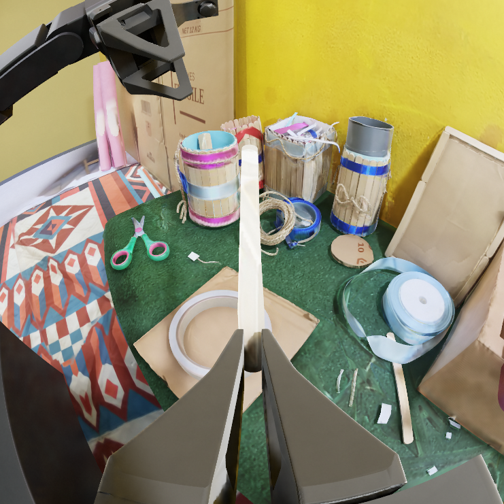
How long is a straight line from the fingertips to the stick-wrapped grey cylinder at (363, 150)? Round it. around 28cm
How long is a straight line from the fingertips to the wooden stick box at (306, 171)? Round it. around 30cm
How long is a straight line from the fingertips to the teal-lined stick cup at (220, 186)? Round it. around 26cm
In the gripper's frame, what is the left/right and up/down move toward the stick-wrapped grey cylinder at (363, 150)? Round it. 14cm to the right and 6cm up
